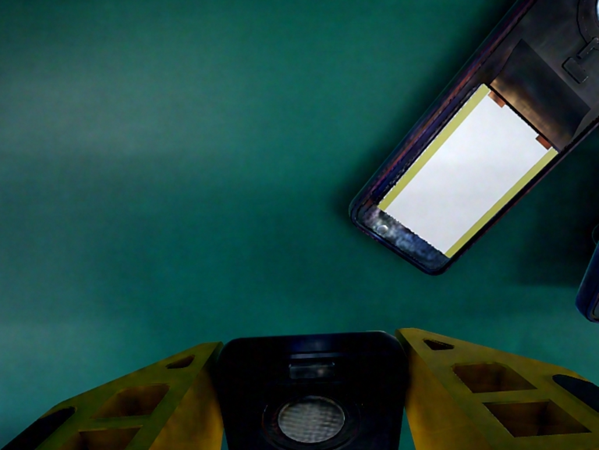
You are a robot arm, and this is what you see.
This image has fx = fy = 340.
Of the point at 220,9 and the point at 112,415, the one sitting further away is the point at 220,9.
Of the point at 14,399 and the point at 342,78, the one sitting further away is the point at 14,399.
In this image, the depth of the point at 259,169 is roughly 12.3 centimeters.
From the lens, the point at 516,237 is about 13.6 centimeters away.
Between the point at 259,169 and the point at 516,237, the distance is 10.5 centimeters.
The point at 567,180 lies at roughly 12.7 centimeters from the camera.
